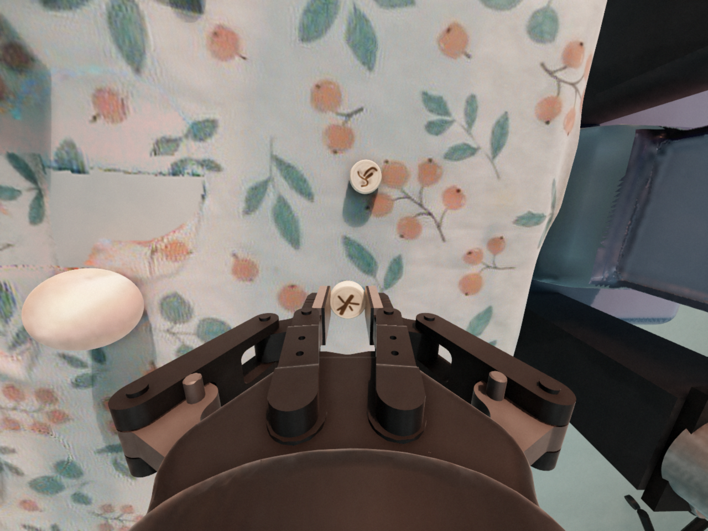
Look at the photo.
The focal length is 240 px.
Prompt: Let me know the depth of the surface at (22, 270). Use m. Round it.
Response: Looks like 0.21 m.

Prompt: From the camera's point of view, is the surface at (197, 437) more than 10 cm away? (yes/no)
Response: no

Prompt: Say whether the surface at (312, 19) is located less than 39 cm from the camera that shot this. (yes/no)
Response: yes

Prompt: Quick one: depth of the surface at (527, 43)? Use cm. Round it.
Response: About 17 cm from the camera.

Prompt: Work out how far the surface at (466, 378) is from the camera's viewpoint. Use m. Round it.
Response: About 0.09 m from the camera.

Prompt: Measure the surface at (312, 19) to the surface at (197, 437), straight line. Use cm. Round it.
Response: Around 24 cm.

